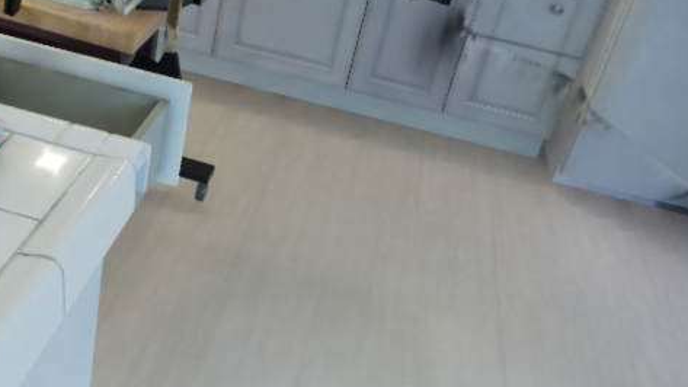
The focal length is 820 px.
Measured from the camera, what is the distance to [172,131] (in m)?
1.029

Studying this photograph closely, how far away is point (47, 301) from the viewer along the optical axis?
0.551 metres

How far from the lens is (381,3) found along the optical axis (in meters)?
2.728

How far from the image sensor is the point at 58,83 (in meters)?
1.002

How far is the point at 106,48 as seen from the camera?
41.55 inches

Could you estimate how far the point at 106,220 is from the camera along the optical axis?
2.134ft

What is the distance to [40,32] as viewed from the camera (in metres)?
1.057
